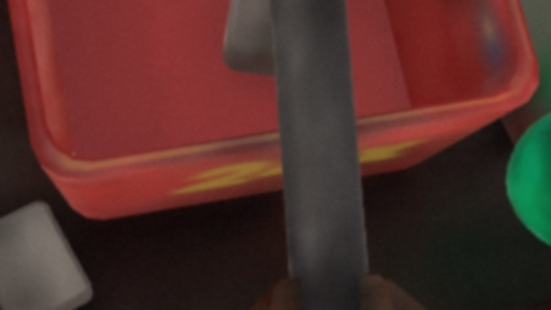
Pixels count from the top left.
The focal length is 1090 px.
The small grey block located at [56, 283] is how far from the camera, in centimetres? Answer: 21.1 cm.
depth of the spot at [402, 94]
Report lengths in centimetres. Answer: 23.9 cm.
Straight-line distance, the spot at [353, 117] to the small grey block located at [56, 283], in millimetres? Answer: 95 mm.
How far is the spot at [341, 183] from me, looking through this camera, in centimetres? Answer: 13.5 cm.
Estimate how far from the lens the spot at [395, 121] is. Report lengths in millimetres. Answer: 181 mm.
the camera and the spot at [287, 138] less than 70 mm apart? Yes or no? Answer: No.
